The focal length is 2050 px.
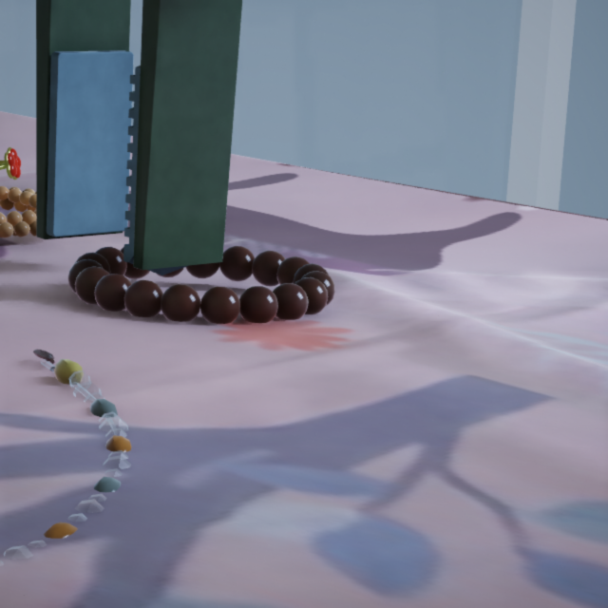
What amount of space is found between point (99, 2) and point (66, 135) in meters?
0.034

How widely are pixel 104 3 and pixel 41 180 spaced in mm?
47

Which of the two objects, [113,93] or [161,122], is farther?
[113,93]

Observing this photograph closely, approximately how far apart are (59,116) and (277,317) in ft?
0.264

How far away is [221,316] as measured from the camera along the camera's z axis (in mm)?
457

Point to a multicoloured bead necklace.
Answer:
(76, 376)

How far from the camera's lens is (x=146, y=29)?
18.42 inches

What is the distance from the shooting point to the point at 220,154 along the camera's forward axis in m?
0.485

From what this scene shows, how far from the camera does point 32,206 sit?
587mm

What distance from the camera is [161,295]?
18.16 inches

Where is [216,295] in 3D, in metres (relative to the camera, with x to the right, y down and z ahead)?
(-0.020, -0.002, 0.457)

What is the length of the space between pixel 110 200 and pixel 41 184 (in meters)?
0.019

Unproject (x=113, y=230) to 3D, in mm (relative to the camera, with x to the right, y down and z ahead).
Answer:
(-48, -19, 519)

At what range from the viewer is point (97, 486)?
0.325m

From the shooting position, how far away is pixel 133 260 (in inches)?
18.92

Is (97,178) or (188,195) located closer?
(188,195)

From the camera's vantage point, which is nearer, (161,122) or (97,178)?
(161,122)

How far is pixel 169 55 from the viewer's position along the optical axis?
469 millimetres

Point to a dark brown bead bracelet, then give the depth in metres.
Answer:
(296, 273), 0.493 metres
